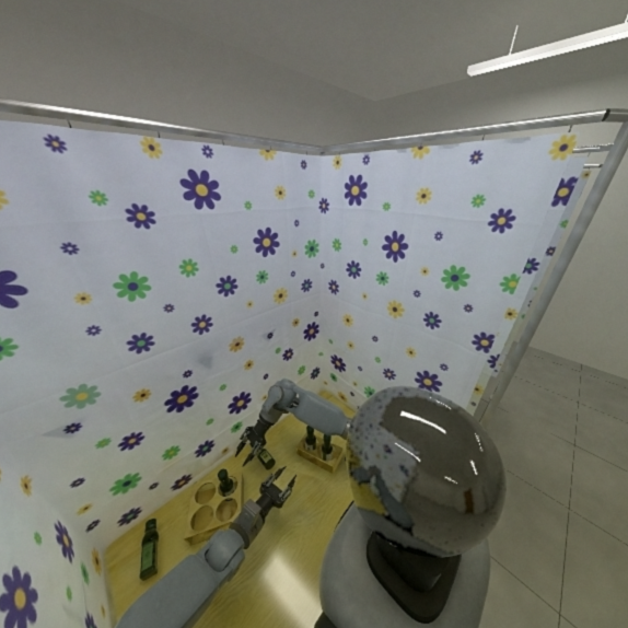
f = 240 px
The small wooden bottle rack @ (328,466) is more remote from the camera than the green oil bottle @ (151,546) by 9 inches.
The point at (349,568) lies at roughly 13 inches from the camera.
Comparing the point at (342,427) with the point at (363,461), the nearer to the camera is the point at (363,461).
The estimated depth of the point at (400,473) from the camera is 9 inches.
Checking the point at (251,428) against the point at (570,593), the farther from the camera turns out to be the point at (570,593).
The distance between the lens and the point at (179,617) is 17 inches.
